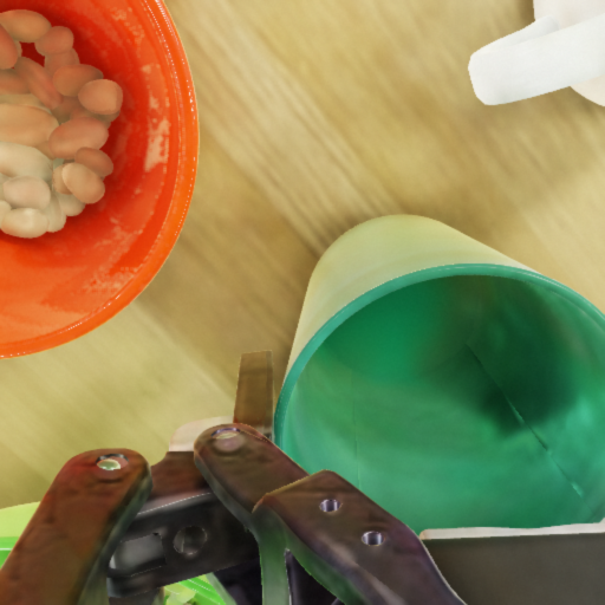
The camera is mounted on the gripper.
side offset from the jaws to the legume @ (x=12, y=98): Left 10.9 centimetres
distance camera to the legume @ (x=12, y=98): 19.0 centimetres
